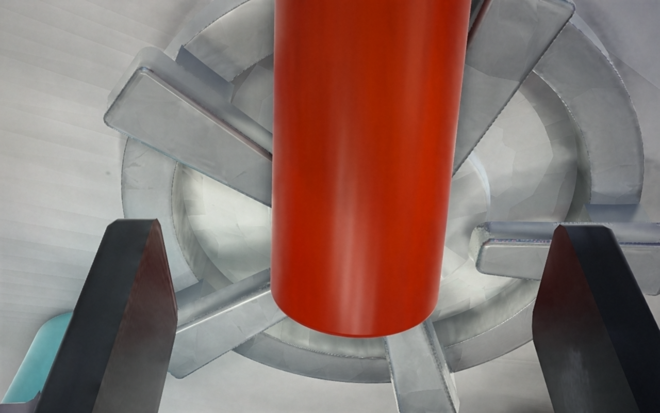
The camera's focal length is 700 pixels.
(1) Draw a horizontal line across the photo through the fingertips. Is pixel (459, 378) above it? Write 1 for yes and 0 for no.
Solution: 0.
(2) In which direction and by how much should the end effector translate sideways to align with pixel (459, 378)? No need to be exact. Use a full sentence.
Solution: The lateral move that lines the hand up with pixel (459, 378) is 4 cm to the right.
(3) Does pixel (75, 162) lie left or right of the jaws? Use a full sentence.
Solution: To bring the tool in line with pixel (75, 162), nudge it left.
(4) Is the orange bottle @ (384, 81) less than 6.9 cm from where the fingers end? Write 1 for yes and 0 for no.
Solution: 1
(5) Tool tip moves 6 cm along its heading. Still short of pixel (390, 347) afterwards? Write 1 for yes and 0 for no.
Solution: 0
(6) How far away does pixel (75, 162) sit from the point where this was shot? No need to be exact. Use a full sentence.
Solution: Pixel (75, 162) appears at a camera distance of 18 cm.
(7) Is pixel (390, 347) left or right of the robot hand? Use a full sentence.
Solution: To line up with pixel (390, 347), the gripper must shift right.
